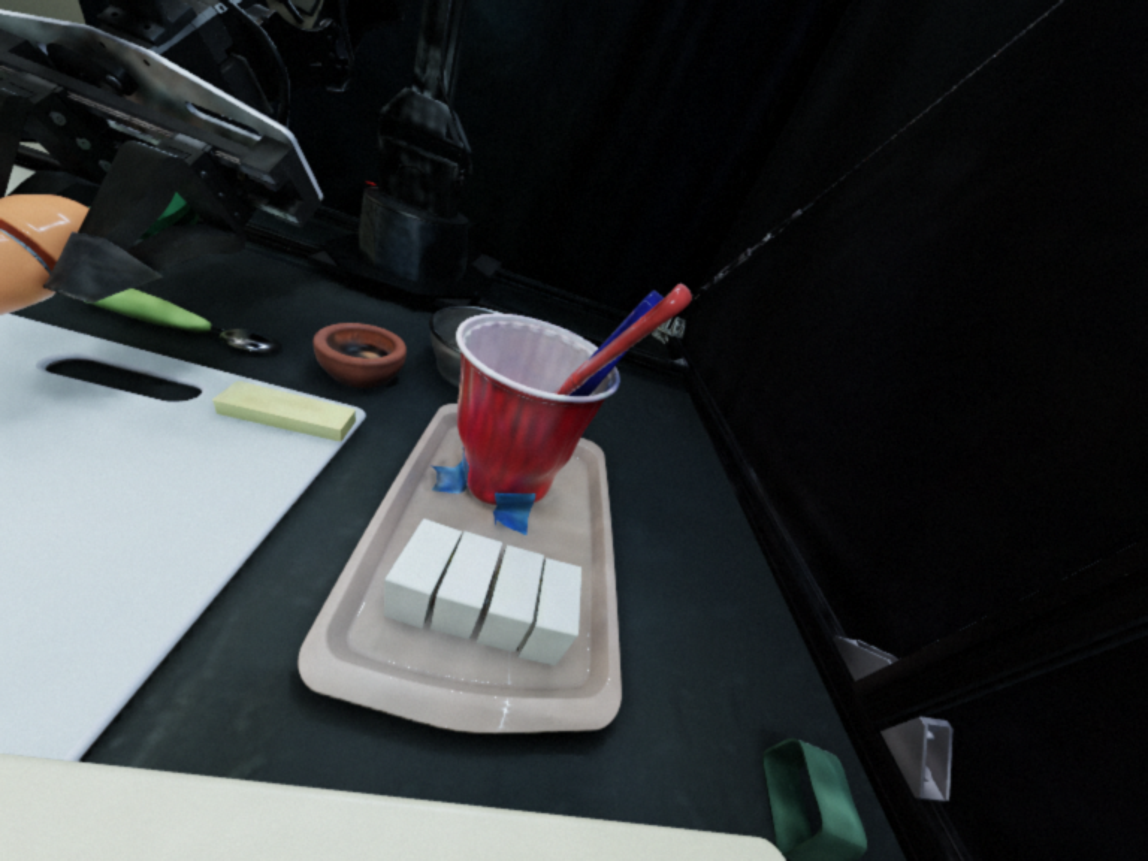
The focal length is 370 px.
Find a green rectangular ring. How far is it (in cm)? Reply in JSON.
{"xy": [837, 810], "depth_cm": 15.7}
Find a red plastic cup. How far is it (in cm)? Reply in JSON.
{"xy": [520, 440], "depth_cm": 20.4}
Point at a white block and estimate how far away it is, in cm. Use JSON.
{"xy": [455, 615], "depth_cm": 17.3}
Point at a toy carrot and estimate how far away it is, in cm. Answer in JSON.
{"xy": [48, 232], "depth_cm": 16.3}
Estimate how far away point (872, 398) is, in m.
0.286
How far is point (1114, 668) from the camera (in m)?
0.152
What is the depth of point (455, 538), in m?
0.189
